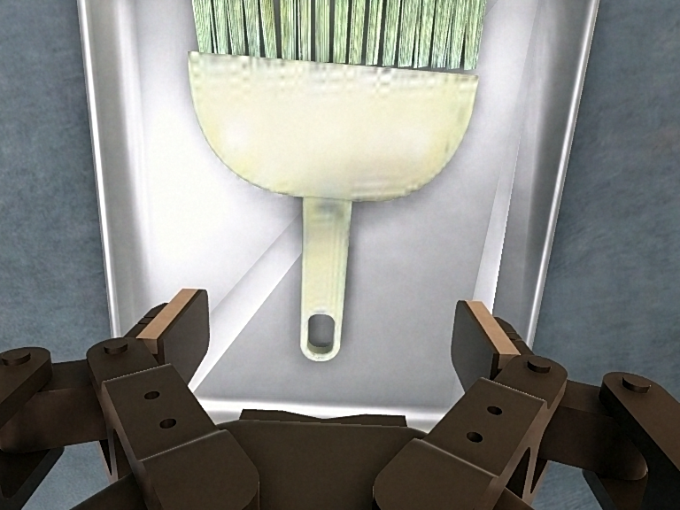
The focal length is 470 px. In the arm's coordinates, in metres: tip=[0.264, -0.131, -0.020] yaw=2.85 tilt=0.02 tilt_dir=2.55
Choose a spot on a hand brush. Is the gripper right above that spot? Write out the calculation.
Hand brush: at (266, 127)
Spot straight below the gripper: (332, 256)
Offset right in the image ~ -0.030 m
Offset up in the image ~ 0.057 m
Image right, in the arm's axes = (cos(yaw), sin(yaw)) = (cos(2.85), sin(2.85)) = (-0.958, 0.287)
Image up, in the arm's axes = (-sin(yaw), cos(yaw)) = (-0.287, -0.958)
Move = offset right * image right + offset up * image up = -0.030 * (-0.958, 0.287) + 0.057 * (-0.287, -0.958) = (0.012, -0.063) m
Goal = tip + move = (0.264, -0.131) + (0.012, -0.063) = (0.276, -0.194) m
Length of the move = sqrt(0.012**2 + (-0.063)**2) = 0.064 m
Lined up (within 0.02 m)? 0.064 >= 0.02, so no
